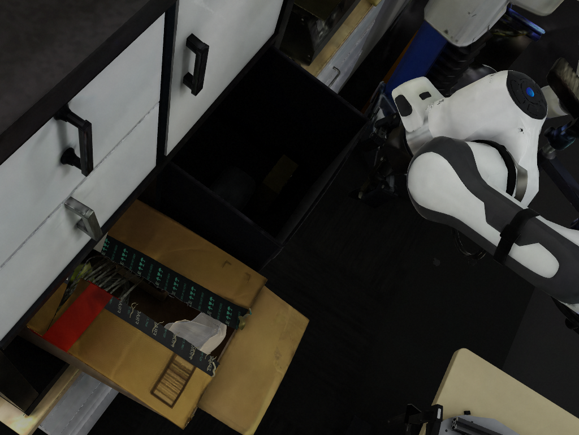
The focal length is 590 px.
Q: Let me know how far beyond the spot at pixel [69, 37] the small carton seen at [272, 179] sits along the viewing direction.
A: 2.3 feet
Q: Do you think the spot at pixel [381, 353] or the coil seen at [115, 280] is closer to the camera?
A: the coil seen at [115, 280]
Q: The spot at pixel [257, 323] and the spot at pixel [468, 338]: how much farther off is the second one?
A: 4.3 feet
Q: Work out how far the spot at pixel [202, 155] is from the camera's viewpoint.
A: 4.3 feet
Q: depth check: the spot at pixel [517, 383] beyond the spot at pixel [430, 342]? (yes/no)
A: no
Q: In the actual world, the spot at pixel [69, 37] is how far from the spot at pixel [257, 323]?
A: 1.9 feet
